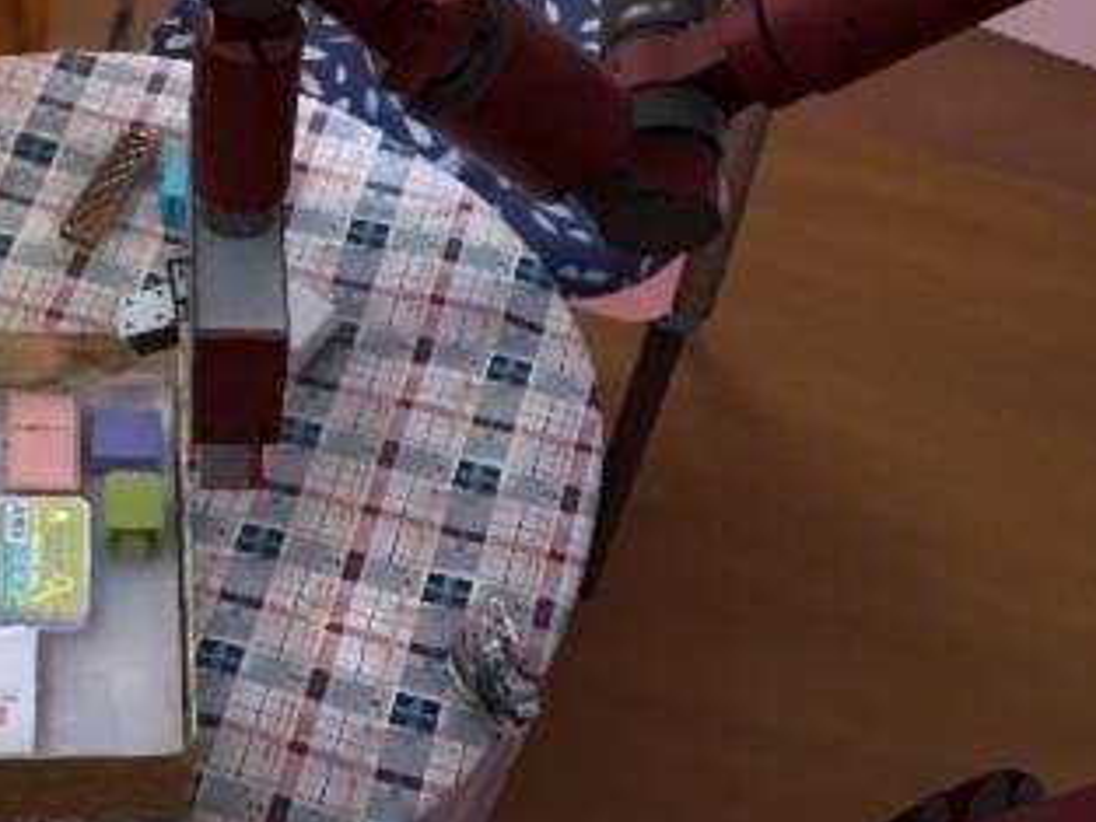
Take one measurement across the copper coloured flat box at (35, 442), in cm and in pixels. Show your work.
Real size ≈ 4.3 cm
Opposite edges: (4, 442), (80, 442)
Size in the image = 80 - 4 = 76 px
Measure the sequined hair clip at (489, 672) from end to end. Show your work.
Real size ≈ 6.8 cm
Opposite edges: (469, 622), (515, 737)
Size in the image = sqrt((515 - 469)^2 + (737 - 622)^2) = 124 px
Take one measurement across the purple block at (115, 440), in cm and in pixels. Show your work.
Real size ≈ 3.9 cm
Opposite edges: (91, 440), (160, 440)
Size in the image = 160 - 91 = 69 px
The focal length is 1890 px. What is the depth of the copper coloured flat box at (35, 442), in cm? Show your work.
Depth = focal length * real size / size in the image = 1890 * 4.3 / 76 = 106.9 cm
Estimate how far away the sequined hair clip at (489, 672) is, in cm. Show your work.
Depth = focal length * real size / size in the image = 1890 * 6.8 / 124 = 103.6 cm
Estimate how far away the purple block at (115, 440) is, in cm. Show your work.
Depth = focal length * real size / size in the image = 1890 * 3.9 / 69 = 106.8 cm
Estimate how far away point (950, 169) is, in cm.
216.0
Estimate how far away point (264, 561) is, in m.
1.081
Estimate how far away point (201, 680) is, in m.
1.028
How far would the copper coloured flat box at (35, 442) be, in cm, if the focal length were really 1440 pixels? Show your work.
Depth = focal length * real size / size in the image = 1440 * 4.3 / 76 = 81.5 cm
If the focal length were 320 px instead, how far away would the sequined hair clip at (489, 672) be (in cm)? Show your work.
Depth = focal length * real size / size in the image = 320 * 6.8 / 124 = 17.5 cm
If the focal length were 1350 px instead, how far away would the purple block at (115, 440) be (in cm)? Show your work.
Depth = focal length * real size / size in the image = 1350 * 3.9 / 69 = 76.3 cm
